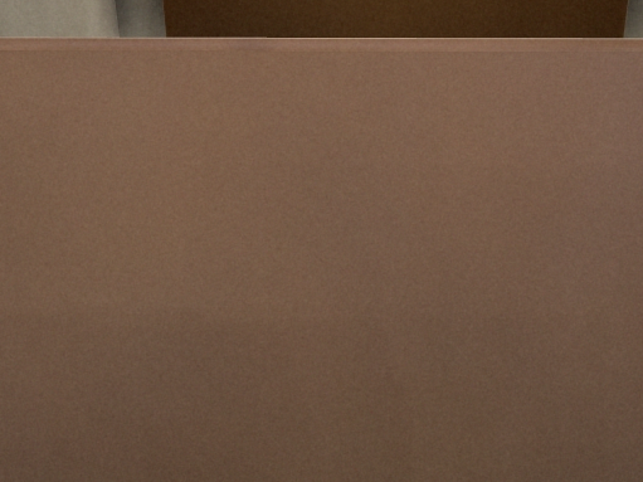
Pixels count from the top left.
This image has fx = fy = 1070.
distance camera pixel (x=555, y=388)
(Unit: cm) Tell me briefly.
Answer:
Close to 9.7 centimeters.
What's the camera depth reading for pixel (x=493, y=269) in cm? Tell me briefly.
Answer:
I'd estimate 9.7 centimeters.
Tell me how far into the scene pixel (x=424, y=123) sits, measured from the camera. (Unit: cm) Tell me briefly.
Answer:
Looks like 9.8 centimeters.
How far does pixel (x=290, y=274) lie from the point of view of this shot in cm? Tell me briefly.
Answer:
About 9.8 centimeters.
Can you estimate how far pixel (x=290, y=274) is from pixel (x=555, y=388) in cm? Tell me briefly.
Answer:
About 2.6 centimeters, straight-line.
